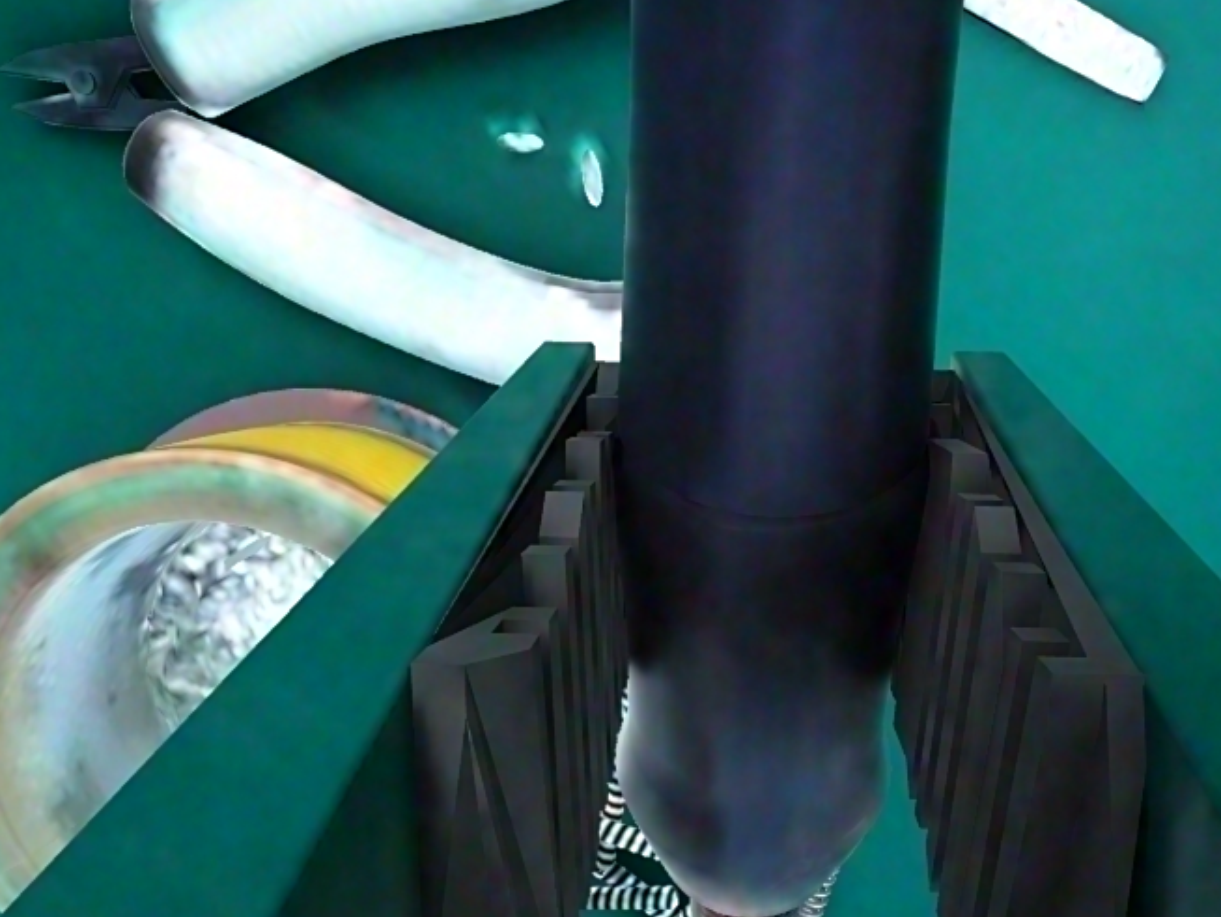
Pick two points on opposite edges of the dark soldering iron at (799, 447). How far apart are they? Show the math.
True size ≈ 2.0 cm
Edges: (614, 440), (929, 452)
Size in the image = sqrt((929 - 614)^2 + (452 - 440)^2) = 315 px
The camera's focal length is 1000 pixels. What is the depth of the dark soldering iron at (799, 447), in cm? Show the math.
Depth = focal length * true size / size in the image = 1000 * 2.0 / 315 = 6.3 cm
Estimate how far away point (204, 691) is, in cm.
19.3
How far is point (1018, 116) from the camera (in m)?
0.17
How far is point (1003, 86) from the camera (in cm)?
17.2
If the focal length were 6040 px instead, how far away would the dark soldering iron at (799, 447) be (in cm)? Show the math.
Depth = focal length * true size / size in the image = 6040 * 2.0 / 315 = 38.3 cm
